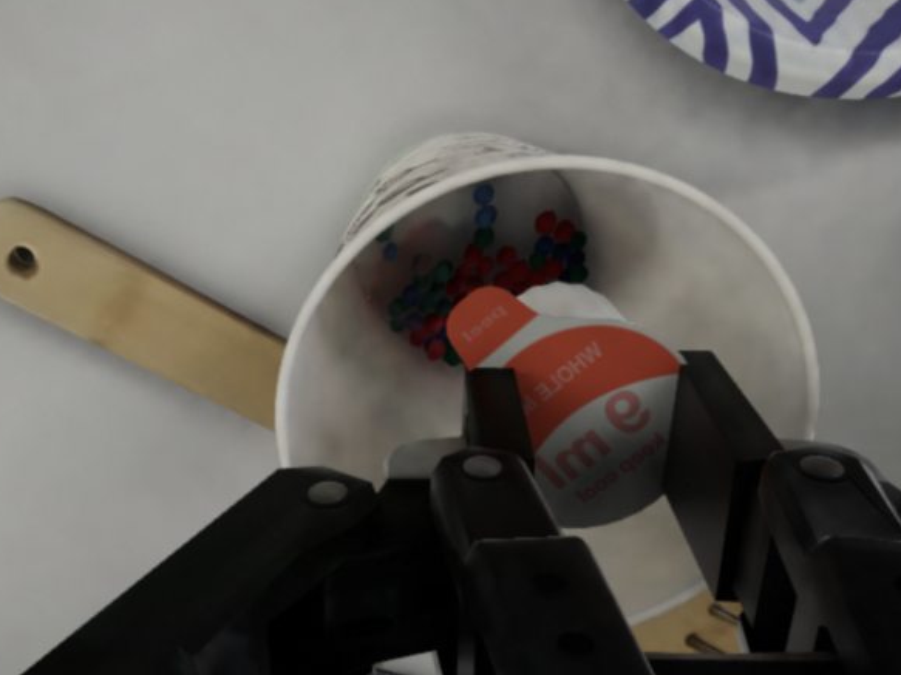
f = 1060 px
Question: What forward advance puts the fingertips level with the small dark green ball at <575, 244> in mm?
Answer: 106

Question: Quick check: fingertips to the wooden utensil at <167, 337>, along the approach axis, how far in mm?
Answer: 107

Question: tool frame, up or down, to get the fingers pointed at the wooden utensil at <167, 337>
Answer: down

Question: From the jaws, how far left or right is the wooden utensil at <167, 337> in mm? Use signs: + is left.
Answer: 87

